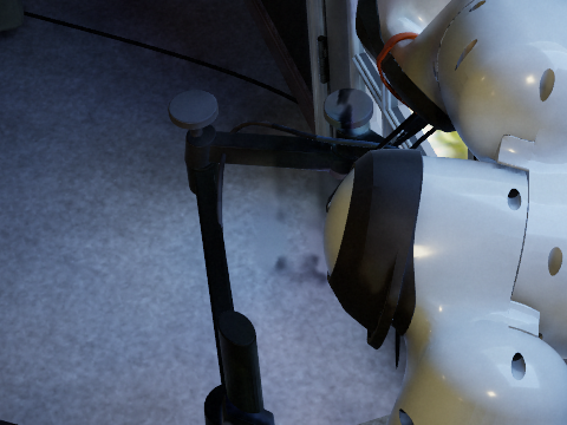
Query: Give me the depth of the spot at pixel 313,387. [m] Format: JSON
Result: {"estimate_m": 2.52}
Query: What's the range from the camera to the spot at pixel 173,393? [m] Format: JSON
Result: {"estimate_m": 2.54}
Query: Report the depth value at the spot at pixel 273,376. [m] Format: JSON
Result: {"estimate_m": 2.55}
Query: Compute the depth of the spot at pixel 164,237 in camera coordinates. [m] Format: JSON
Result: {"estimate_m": 2.79}
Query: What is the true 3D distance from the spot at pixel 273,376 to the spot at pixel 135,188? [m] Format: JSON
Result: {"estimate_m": 0.55}
